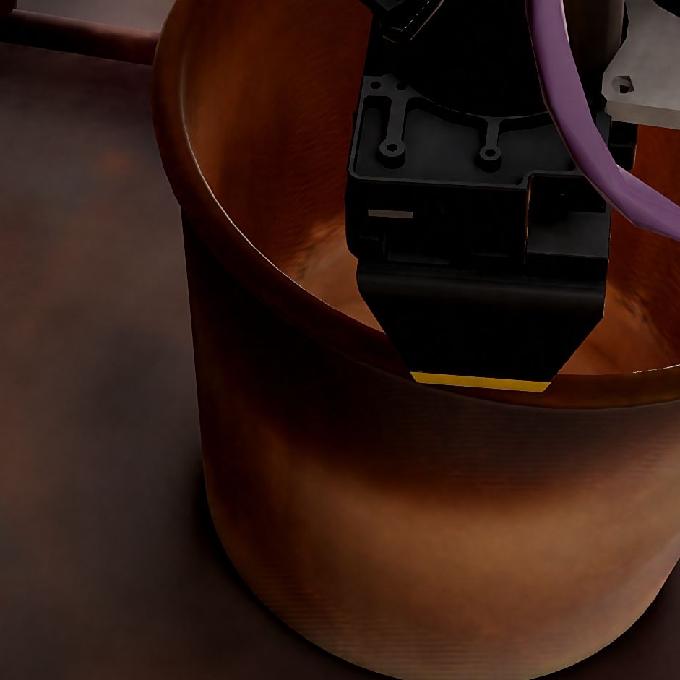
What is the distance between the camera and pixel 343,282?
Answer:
~34.5 inches
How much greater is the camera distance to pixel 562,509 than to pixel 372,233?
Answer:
~7.2 inches
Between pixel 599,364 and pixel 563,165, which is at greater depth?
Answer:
pixel 599,364
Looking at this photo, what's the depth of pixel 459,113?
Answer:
~18.1 inches
